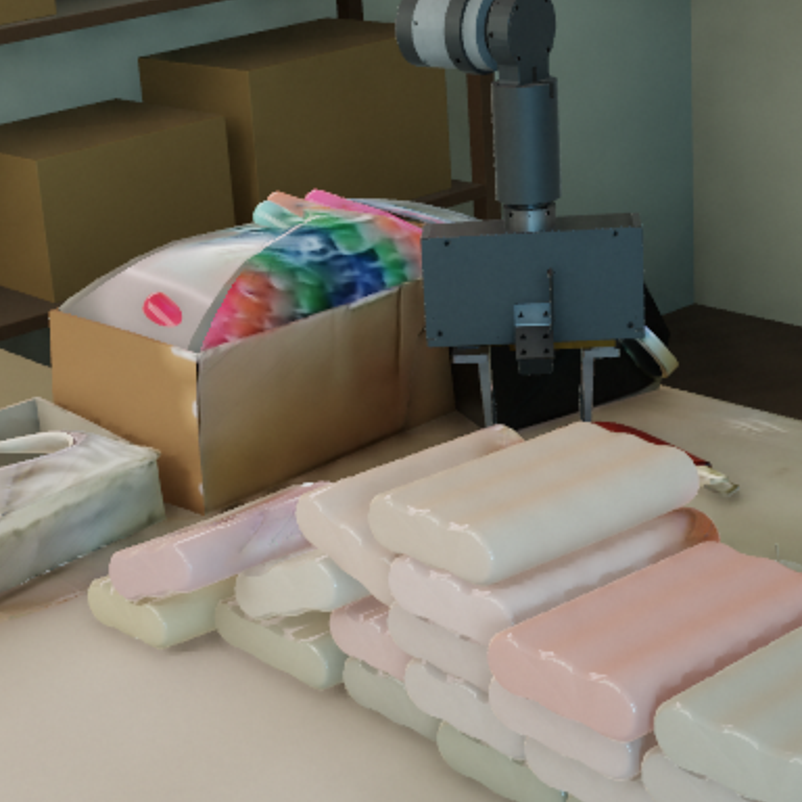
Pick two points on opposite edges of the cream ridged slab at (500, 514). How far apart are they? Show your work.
Physical size: about 17.5 cm
Edges: (396, 553), (680, 449)
Size in pixels = sqrt((680 - 396)^2 + (553 - 449)^2) = 302 px
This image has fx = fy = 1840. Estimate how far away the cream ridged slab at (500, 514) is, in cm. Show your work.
Distance from the camera = focal length * physical size / size in pixels = 1840 * 17.5 / 302 = 106.6 cm
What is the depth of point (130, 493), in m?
1.415
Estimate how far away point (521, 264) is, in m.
1.320
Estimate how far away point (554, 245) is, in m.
1.311
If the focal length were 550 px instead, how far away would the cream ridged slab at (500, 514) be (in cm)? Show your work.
Distance from the camera = focal length * physical size / size in pixels = 550 * 17.5 / 302 = 31.9 cm
